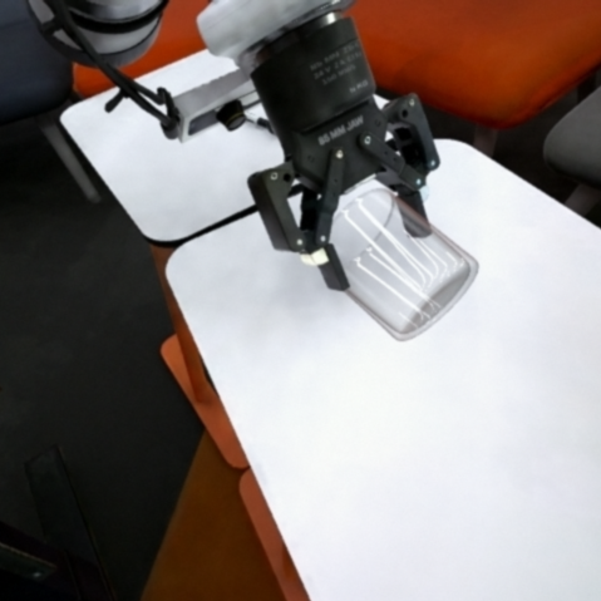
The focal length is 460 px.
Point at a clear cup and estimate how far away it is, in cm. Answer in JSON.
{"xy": [427, 280], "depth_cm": 29.5}
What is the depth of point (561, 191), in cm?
132.1
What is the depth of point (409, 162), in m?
0.36
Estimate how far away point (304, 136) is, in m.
0.31
